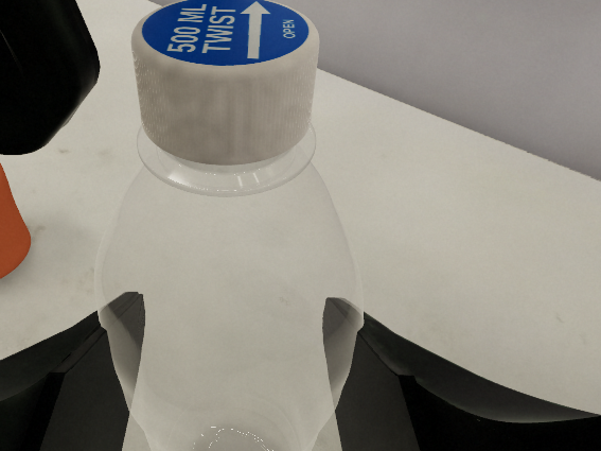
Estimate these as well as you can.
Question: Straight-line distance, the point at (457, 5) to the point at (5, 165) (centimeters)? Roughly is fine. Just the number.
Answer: 42

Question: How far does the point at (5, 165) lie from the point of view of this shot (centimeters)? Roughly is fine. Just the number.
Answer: 37

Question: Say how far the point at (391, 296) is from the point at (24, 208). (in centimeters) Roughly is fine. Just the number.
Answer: 27

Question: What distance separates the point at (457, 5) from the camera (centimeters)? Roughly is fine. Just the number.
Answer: 44

